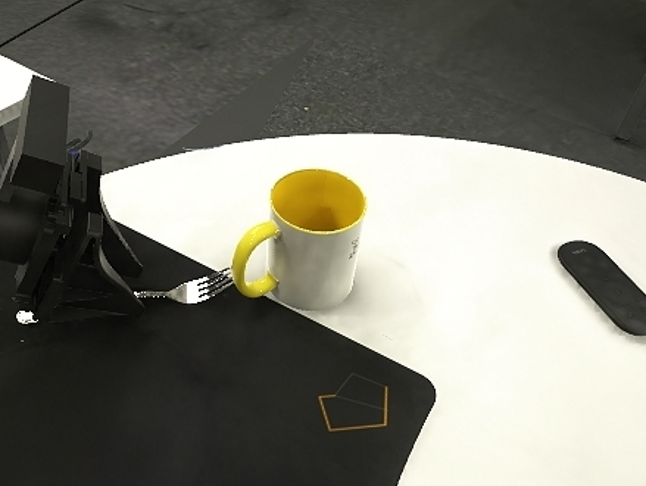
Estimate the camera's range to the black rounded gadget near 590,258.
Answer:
25.3 inches
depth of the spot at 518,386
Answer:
21.2 inches
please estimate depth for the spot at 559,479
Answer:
19.1 inches
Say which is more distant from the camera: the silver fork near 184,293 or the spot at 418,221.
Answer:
the spot at 418,221
